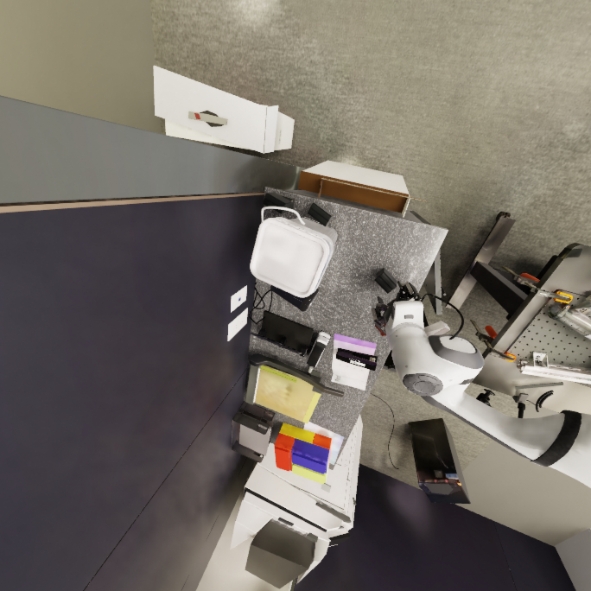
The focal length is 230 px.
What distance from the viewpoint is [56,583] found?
0.488 metres

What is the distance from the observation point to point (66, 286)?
0.346 metres

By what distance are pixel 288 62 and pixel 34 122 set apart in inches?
62.71

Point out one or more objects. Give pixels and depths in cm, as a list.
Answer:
- grey cylinder (572, 320): 70.0 cm
- open box (373, 193): 95.9 cm
- black stapler (348, 355): 96.3 cm

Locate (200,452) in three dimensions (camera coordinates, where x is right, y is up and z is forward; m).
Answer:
(-0.399, -0.670, 0.994)

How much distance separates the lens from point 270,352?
1142mm

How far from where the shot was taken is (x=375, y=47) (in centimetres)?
120.5

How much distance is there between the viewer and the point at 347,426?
1.181m

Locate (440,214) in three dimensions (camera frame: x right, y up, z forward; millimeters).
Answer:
(892, 490, 1402)

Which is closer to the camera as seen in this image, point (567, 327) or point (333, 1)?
point (567, 327)

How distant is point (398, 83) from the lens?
1.230m

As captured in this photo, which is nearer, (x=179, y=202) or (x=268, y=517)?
(x=179, y=202)

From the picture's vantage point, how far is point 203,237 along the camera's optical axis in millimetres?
595

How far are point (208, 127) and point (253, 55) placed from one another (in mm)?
598

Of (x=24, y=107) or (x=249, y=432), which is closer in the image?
(x=24, y=107)

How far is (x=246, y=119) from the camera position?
1161 mm

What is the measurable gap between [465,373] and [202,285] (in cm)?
65.6

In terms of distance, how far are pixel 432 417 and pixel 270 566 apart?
1.606 metres
